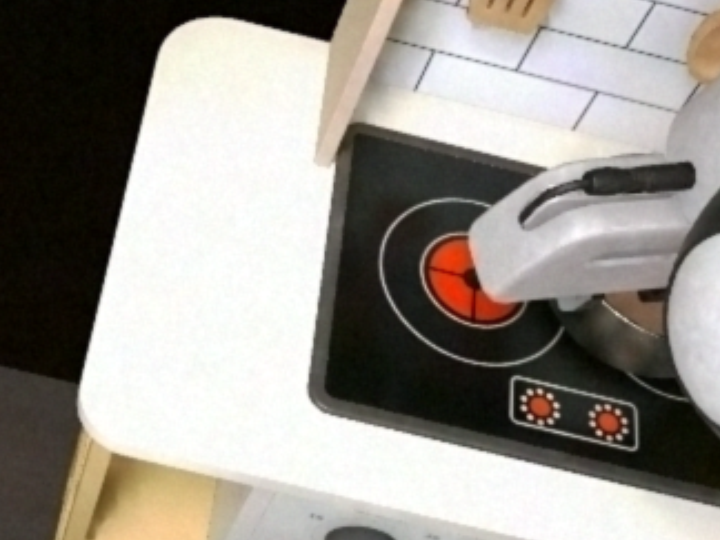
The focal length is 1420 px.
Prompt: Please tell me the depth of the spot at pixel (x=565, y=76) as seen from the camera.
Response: Around 83.7 centimetres

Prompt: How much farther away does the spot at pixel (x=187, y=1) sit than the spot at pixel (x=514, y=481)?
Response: Around 87.3 centimetres

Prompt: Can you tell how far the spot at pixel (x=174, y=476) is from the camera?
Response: Around 88.1 centimetres

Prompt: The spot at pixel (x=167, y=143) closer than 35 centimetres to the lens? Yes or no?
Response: No

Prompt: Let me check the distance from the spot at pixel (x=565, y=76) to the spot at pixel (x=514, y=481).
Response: Around 24.5 centimetres

